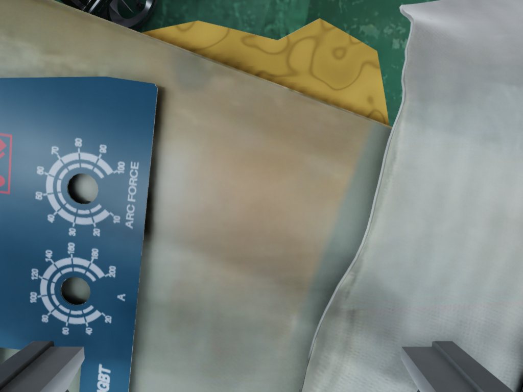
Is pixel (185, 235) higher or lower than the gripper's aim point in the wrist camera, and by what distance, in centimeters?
3.1 cm up

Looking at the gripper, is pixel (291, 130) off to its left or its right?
Right

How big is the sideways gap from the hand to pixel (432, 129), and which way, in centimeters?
5.0 cm to the right

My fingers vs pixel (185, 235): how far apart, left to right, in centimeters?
1.8 cm to the left

